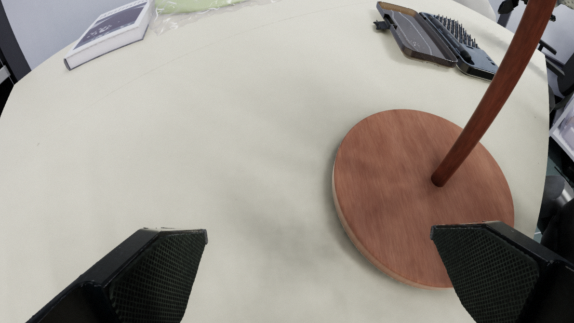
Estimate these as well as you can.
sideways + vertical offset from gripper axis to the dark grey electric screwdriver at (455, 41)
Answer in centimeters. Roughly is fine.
21 right and 16 up

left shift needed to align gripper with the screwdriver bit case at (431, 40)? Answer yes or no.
no

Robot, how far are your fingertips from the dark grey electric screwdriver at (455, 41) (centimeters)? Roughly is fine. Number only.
35

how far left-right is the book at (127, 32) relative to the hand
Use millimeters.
284 left

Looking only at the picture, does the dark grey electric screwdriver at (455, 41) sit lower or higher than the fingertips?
higher

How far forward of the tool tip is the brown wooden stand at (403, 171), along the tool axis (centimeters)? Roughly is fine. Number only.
7

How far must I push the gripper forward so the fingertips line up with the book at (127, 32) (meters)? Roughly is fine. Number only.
0.23

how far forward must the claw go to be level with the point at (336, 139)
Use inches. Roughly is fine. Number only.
4

